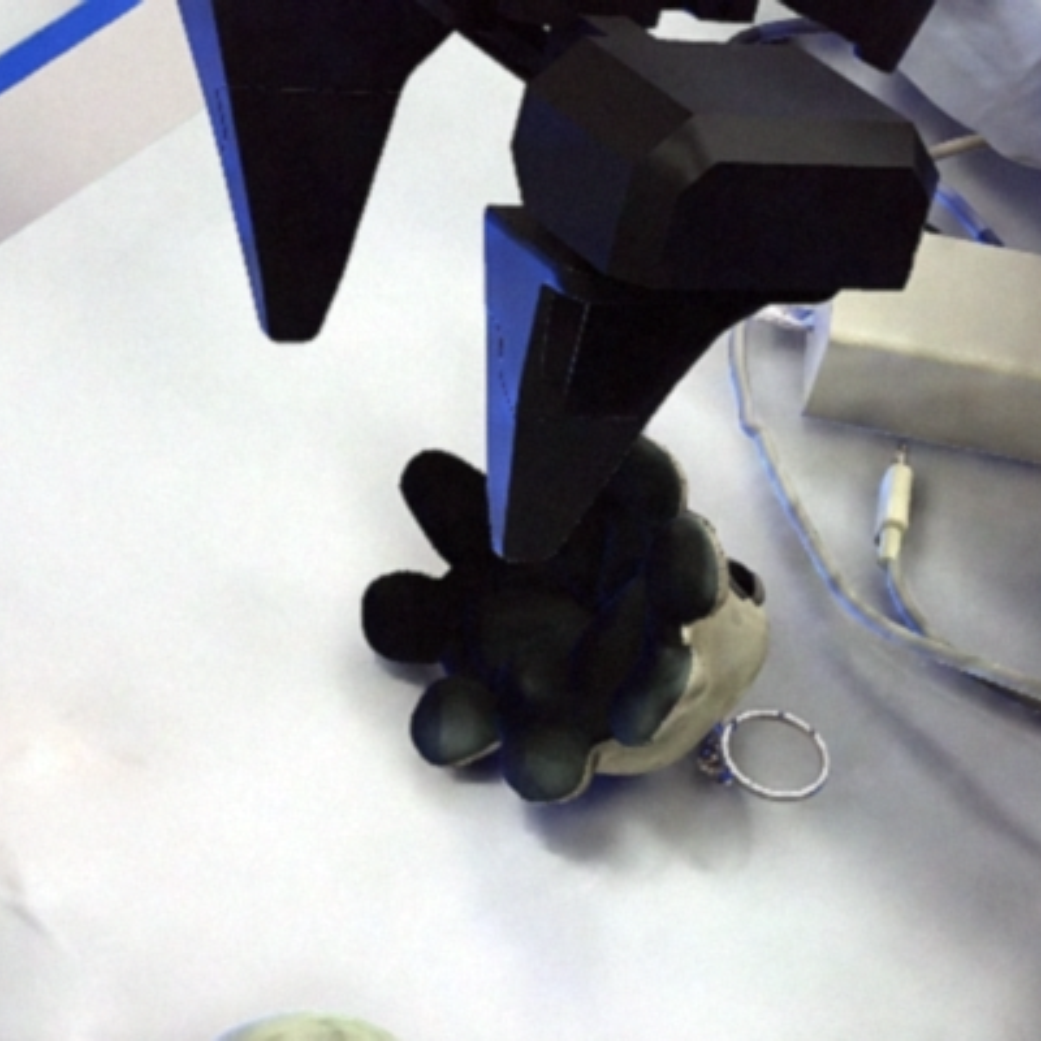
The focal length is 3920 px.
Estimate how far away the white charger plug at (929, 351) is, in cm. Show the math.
Actual size: about 5.0 cm
Edges: (913, 439), (952, 236)
Apparent size = sqrt((952 - 913)^2 + (439 - 236)^2) = 207 px
Depth = focal length * actual size / apparent size = 3920 * 5.0 / 207 = 94.7 cm
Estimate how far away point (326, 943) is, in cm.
80.6
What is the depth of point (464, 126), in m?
0.98
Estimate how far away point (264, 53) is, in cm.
72.7
